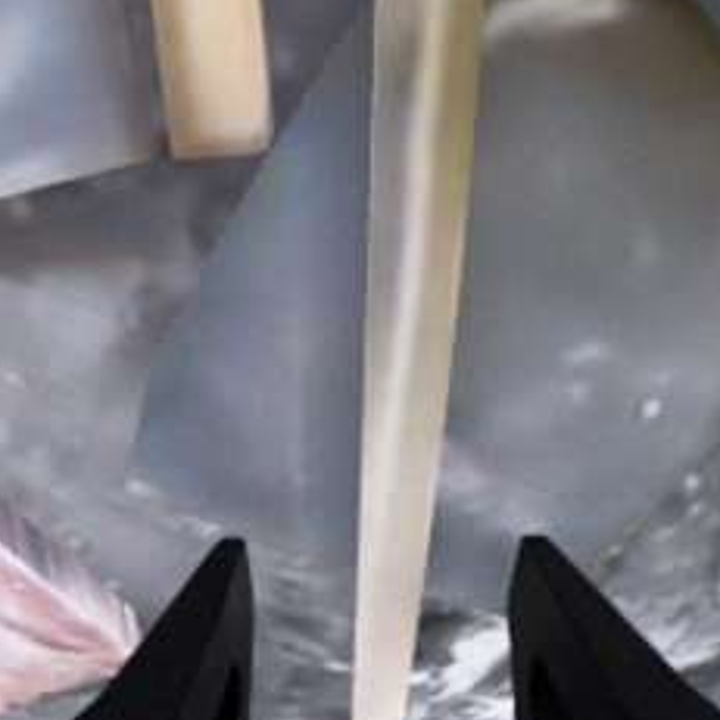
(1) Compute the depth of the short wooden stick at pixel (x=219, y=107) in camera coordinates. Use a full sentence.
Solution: The estimated depth of the short wooden stick at pixel (x=219, y=107) from the camera is 6 centimeters.
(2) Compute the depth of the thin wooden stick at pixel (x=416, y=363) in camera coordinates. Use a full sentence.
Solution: The estimated depth of the thin wooden stick at pixel (x=416, y=363) from the camera is 8 centimeters.
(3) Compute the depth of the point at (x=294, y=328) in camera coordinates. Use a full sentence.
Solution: The estimated depth of the point at (x=294, y=328) from the camera is 9 centimeters.
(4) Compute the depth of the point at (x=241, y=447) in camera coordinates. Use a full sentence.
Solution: The estimated depth of the point at (x=241, y=447) from the camera is 10 centimeters.
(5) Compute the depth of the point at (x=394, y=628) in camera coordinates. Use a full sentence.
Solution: The estimated depth of the point at (x=394, y=628) from the camera is 10 centimeters.
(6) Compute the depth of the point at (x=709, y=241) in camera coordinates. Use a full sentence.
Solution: The estimated depth of the point at (x=709, y=241) from the camera is 8 centimeters.
